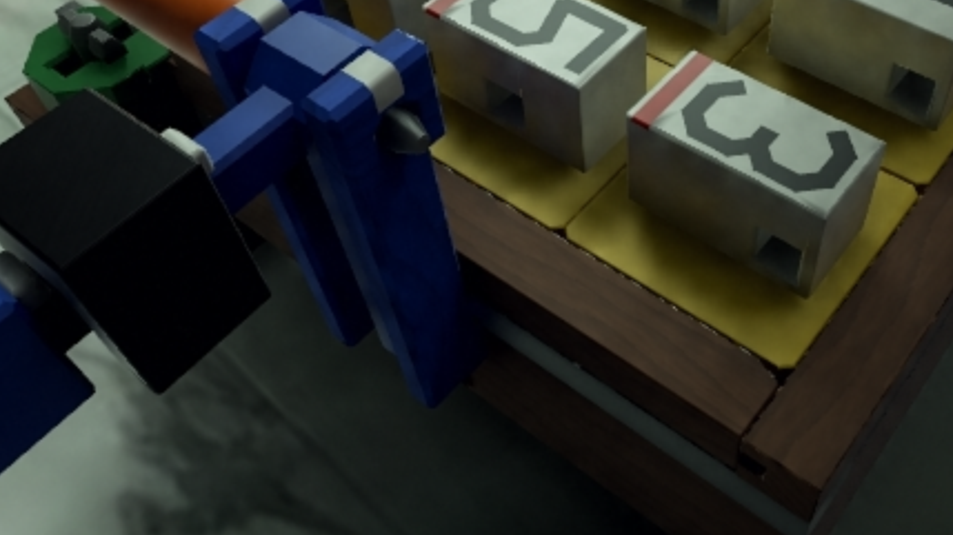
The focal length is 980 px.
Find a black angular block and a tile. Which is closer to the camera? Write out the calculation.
Black angular block: at (145, 200), depth ≈ 11.3 cm
Tile: at (691, 218), depth ≈ 17.0 cm
Compare the depths: 11.3 < 17.0
Closer to the camera: black angular block
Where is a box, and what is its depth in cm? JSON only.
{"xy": [798, 485], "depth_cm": 14.6}
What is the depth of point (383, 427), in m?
0.256
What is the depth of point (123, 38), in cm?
21.8
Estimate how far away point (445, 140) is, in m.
0.190
